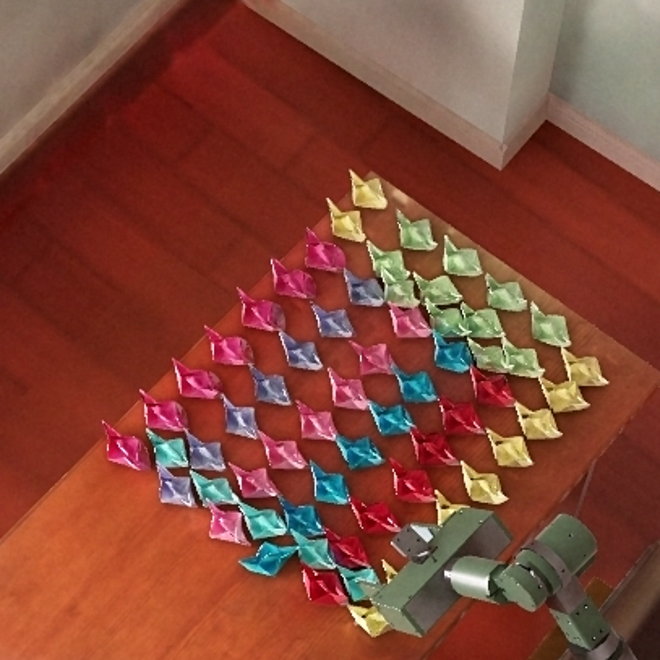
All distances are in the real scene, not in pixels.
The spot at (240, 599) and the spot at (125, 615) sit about 0.14 m from each other.
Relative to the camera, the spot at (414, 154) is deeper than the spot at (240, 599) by 1.19 m.
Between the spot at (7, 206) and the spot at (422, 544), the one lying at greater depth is the spot at (7, 206).
